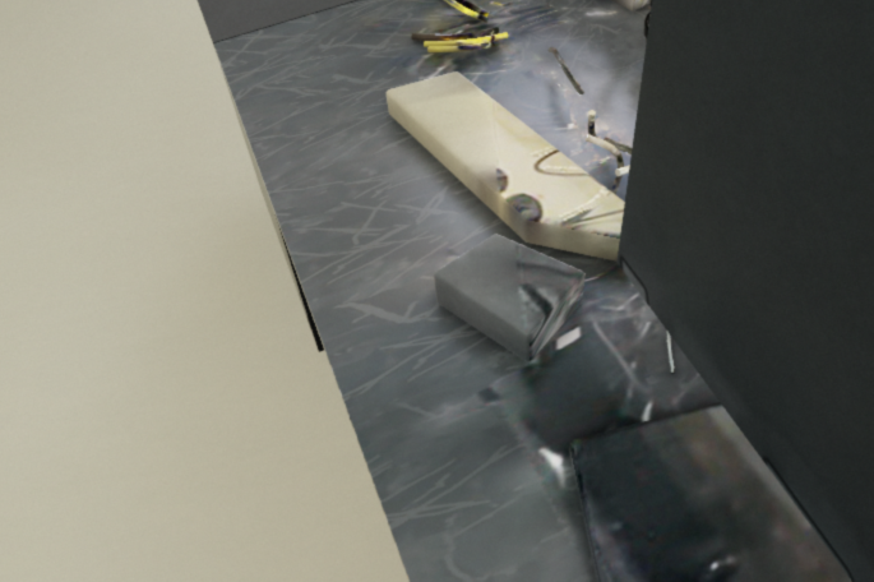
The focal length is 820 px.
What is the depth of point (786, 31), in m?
0.33
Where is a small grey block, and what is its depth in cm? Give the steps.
Position in the image: (514, 303)
Edge pixels: (461, 255), (563, 322)
Apparent span = sqrt((563 - 461)^2 + (322 - 255)^2) = 122 px
Real span ≈ 9.4 cm
Depth = focal length * real span / apparent span = 820 * 9.4 / 122 = 63.2 cm
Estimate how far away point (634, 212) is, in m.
0.52
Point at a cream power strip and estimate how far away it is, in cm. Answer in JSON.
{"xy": [583, 223], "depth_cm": 66.4}
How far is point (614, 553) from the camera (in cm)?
50.6
